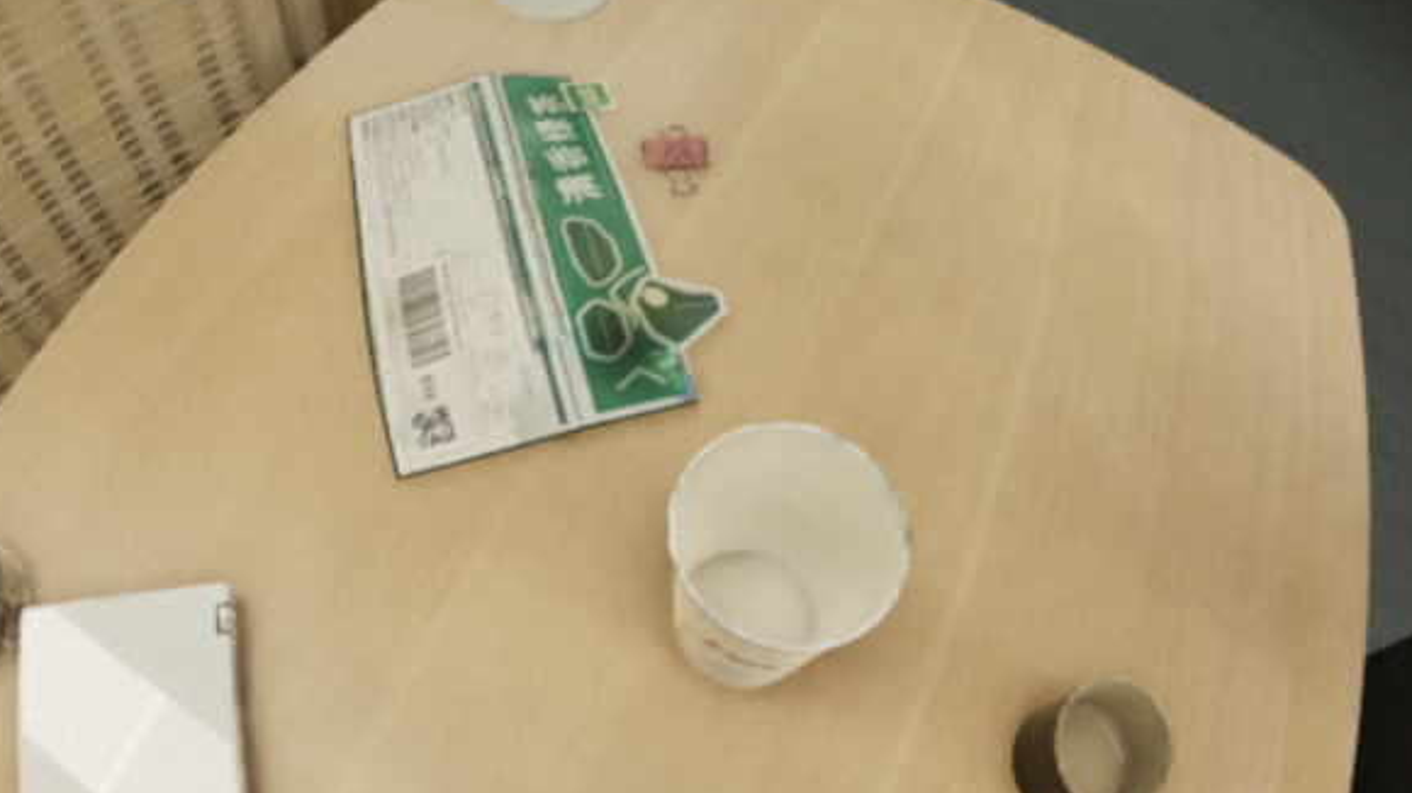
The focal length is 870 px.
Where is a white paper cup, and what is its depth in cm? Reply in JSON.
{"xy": [777, 509], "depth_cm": 31.2}
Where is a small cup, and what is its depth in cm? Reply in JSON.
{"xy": [1062, 779], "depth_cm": 28.4}
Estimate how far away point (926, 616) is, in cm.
34.7
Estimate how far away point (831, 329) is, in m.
0.40
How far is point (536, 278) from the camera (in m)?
0.39
